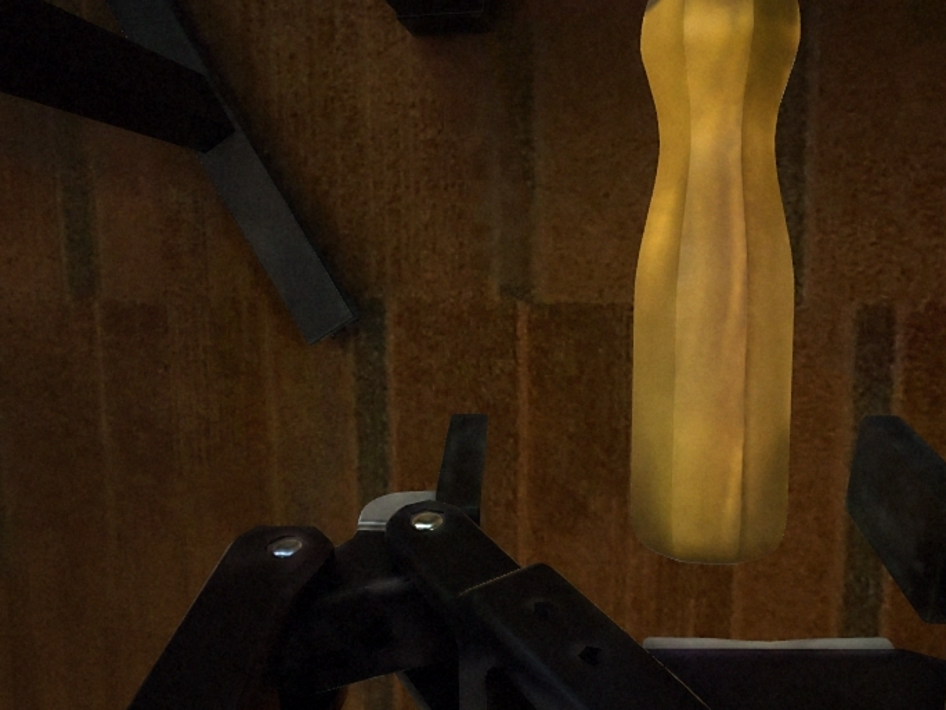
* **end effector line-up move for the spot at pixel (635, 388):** 0.3 cm to the left and 0.3 cm up
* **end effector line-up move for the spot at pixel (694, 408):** 0.7 cm to the right and 0.4 cm up
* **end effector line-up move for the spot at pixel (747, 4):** 1.6 cm to the right and 8.1 cm up
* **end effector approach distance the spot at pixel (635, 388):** 1.8 cm
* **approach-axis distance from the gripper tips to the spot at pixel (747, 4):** 2.8 cm
